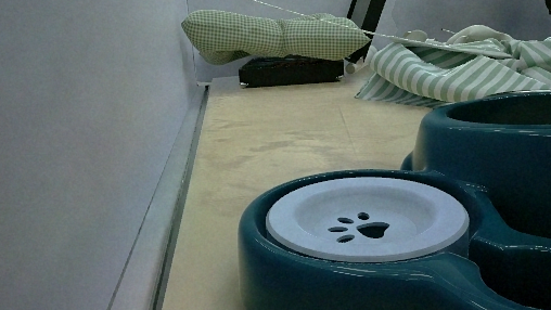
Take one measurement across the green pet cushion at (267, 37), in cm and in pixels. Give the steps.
True span ≈ 31.6 cm
Edge pixels: (187, 37), (367, 37)
Span in the image = 367 − 187 = 180 px
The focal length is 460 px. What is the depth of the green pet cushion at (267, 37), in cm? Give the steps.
Distance = focal length × true span ÷ span in the image = 460 × 31.6 ÷ 180 = 80.8 cm
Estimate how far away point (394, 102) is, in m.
0.628
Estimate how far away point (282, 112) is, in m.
0.628
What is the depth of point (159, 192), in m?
0.399
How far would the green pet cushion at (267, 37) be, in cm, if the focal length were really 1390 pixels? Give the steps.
Distance = focal length × true span ÷ span in the image = 1390 × 31.6 ÷ 180 = 244.0 cm
